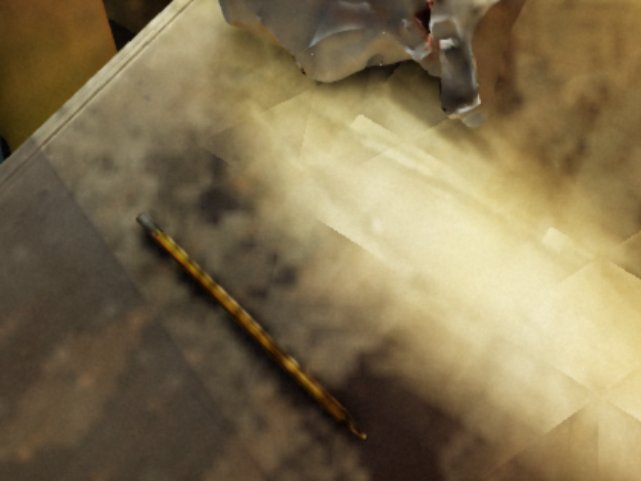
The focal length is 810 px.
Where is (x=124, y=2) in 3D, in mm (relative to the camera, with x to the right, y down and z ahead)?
(-170, -207, 701)

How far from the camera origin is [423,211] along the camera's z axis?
1.566ft

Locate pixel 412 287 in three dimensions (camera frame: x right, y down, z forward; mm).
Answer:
(52, 27, 454)

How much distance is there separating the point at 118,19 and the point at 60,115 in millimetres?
274

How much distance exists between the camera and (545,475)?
0.413 meters

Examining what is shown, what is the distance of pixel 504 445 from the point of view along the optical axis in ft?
1.372

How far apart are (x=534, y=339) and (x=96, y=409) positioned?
9.33 inches

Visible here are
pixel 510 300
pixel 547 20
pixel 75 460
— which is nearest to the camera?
pixel 75 460

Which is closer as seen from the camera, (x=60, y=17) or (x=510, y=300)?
(x=510, y=300)

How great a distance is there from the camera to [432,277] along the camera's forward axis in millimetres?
458

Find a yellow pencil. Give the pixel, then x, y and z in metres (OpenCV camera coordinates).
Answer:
[324, 396], at (0.002, 0.080, 0.414)

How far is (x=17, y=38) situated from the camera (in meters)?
0.571

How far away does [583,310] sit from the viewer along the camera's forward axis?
1.501 feet

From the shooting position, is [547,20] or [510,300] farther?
[547,20]

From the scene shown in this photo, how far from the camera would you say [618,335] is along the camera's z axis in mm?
452

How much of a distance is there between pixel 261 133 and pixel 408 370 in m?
0.169

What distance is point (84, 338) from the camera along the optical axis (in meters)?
0.424

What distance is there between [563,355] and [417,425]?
0.094 meters
